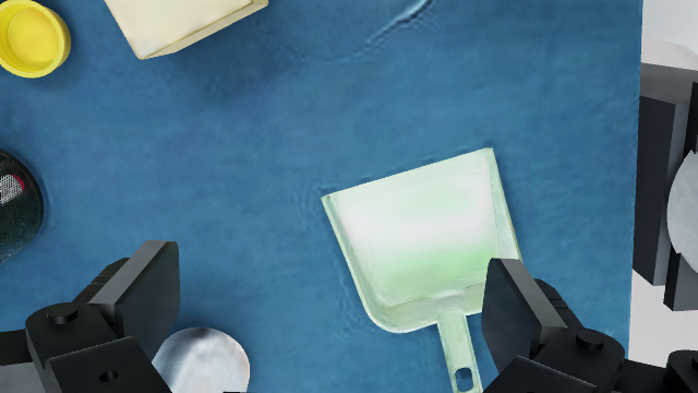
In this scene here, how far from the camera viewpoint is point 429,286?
1.428 ft

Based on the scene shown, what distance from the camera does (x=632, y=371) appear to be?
10.6 centimetres

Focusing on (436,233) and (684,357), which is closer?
(684,357)

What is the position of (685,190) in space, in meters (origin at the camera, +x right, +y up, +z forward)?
(0.235, 0.004, 0.401)

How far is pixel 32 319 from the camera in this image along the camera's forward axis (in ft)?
0.337

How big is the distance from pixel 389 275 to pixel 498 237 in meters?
0.085

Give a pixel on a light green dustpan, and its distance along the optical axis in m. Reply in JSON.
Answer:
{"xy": [423, 230], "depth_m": 0.422}

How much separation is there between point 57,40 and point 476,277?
335 mm

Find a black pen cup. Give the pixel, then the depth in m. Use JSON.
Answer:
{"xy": [33, 195], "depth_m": 0.405}

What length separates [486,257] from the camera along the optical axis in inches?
16.90

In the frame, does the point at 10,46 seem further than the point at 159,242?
Yes

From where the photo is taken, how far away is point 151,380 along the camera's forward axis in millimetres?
80

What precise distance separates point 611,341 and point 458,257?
0.325 meters

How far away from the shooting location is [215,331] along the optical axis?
17.29 inches

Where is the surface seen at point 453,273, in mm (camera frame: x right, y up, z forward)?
(78, -58, 432)

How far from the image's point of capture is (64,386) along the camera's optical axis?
0.254 feet

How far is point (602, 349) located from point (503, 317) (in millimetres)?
32

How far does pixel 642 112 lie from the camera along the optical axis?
44.7cm

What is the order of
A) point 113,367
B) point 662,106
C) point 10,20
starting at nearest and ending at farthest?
1. point 113,367
2. point 10,20
3. point 662,106
